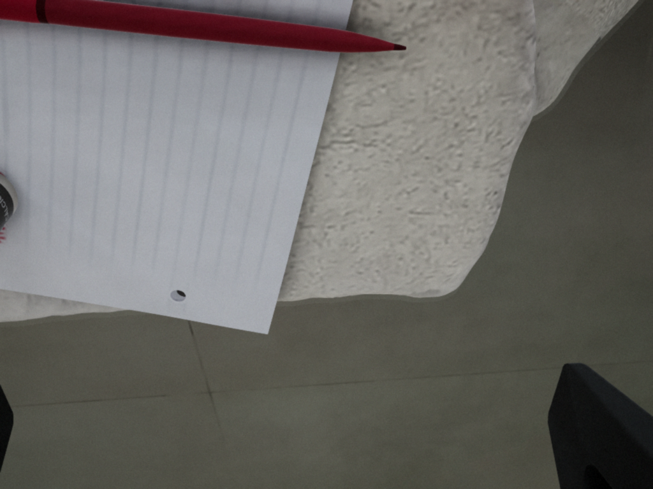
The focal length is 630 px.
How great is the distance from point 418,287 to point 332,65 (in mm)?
100

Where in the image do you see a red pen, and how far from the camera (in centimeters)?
[214, 31], 18.5 centimeters

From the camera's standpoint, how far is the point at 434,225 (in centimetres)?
23.4

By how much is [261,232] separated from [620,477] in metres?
0.17

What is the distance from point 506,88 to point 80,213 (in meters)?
0.15

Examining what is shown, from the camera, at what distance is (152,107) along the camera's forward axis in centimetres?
20.7

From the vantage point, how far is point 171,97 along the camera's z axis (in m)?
0.20

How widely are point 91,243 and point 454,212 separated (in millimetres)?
135

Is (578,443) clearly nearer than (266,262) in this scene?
Yes

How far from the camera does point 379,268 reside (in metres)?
0.25

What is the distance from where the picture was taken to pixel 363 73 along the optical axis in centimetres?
20.4

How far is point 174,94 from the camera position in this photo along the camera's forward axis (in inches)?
8.06

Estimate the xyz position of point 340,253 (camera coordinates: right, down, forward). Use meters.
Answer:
(0.005, 0.004, 0.246)

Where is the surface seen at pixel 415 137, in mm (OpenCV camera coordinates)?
(31, -37, 217)

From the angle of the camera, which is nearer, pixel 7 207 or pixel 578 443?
pixel 578 443

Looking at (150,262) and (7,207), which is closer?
(7,207)

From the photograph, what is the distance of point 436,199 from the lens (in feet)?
0.75

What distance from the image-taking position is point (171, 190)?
0.22m
